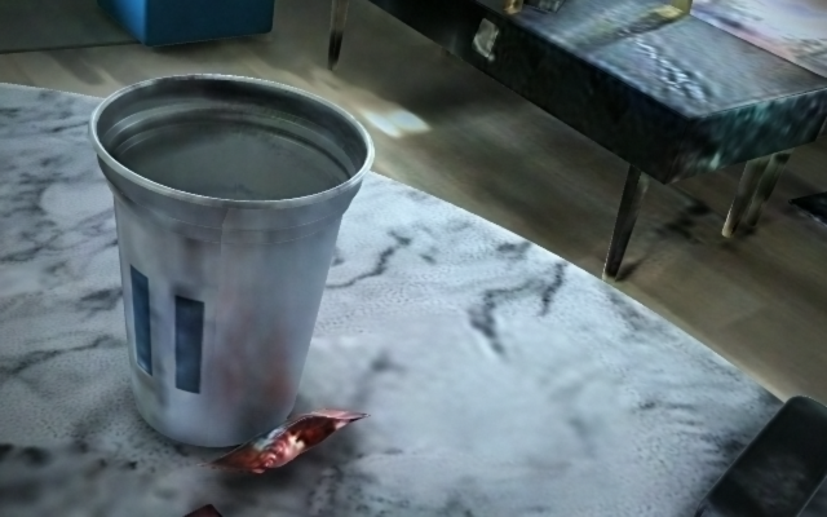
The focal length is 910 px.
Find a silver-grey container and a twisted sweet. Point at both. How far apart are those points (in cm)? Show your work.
Silver-grey container: pixel (213, 234), depth ~ 29.2 cm
Twisted sweet: pixel (288, 433), depth ~ 34.5 cm
Difference in the image plane ~ 7.6 cm
Depth difference = 34.5 - 29.2 = 5.3 cm
Distance = sqrt(difference in the image plane**2 + depth difference**2) = sqrt(7.6**2 + 5.3**2) = 9.3 cm
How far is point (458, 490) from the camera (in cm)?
36.4
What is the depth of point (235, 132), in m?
0.36
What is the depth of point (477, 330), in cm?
45.3
